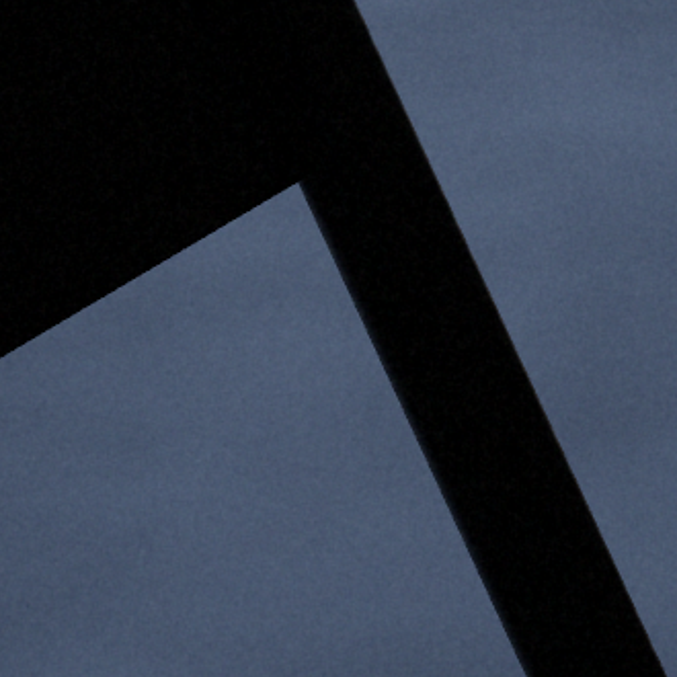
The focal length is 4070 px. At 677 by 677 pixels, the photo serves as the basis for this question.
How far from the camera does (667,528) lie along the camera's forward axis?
7.245 feet

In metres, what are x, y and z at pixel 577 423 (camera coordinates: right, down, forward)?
(0.137, 0.049, 2.339)

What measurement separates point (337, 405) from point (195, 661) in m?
0.31

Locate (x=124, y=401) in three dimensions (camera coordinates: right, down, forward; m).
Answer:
(-0.128, 0.037, 2.432)

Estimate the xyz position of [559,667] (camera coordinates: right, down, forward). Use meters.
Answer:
(0.042, 0.063, 0.777)

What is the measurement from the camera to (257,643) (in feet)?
7.01

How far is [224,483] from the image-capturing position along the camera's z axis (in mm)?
2316

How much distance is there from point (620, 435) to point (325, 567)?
212 mm

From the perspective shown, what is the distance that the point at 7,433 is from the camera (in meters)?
2.41

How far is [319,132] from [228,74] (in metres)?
0.02

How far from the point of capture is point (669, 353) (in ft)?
7.92

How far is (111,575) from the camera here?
2225 millimetres

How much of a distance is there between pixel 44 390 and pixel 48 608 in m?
0.28

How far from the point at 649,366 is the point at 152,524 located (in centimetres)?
32.4

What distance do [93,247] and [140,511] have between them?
155.9 cm

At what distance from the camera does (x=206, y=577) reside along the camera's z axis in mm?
2212

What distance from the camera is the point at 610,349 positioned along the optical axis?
242.8 cm

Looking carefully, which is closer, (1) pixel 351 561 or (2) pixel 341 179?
(2) pixel 341 179

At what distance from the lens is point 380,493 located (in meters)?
2.28
